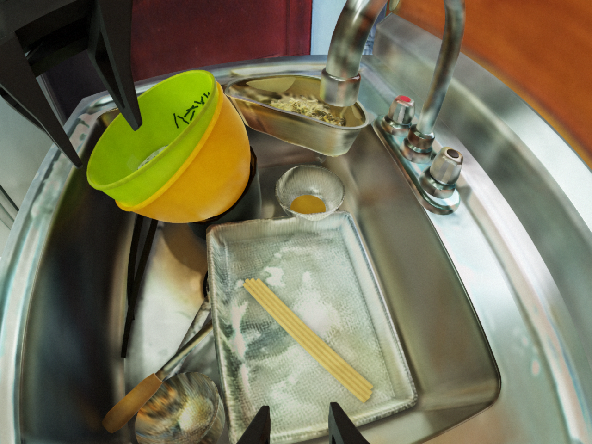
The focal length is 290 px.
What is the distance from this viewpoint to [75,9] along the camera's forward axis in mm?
82

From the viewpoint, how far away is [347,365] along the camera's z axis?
1.067 ft

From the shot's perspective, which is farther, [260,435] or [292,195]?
[292,195]

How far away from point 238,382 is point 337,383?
4.82 inches

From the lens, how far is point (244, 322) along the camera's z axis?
35.6cm

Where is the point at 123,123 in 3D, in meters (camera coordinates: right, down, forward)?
(-0.273, -0.156, 0.379)

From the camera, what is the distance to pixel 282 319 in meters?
0.358

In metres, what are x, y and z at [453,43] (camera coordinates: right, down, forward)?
(0.133, -0.151, 0.183)

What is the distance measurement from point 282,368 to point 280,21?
1272 millimetres

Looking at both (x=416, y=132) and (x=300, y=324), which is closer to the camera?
(x=416, y=132)

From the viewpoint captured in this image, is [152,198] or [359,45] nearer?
[359,45]

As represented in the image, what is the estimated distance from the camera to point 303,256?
16.84 inches

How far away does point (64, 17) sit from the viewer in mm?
82

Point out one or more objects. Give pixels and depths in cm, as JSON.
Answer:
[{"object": "wooden chopsticks", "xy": [335, 368], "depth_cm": 32.2}, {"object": "lime green plastic bowl", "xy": [137, 175], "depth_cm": 25.9}, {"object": "steel tap", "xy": [440, 197], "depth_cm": 25.3}, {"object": "small bowl", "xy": [328, 189], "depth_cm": 49.8}, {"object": "wooden handled utensil", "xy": [136, 398], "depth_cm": 25.2}, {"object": "orange plastic bowl", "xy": [212, 177], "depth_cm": 32.0}]

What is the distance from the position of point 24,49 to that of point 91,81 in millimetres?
1065

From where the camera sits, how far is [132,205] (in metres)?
0.311

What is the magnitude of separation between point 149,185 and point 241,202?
0.146 metres

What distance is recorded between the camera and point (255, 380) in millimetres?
310
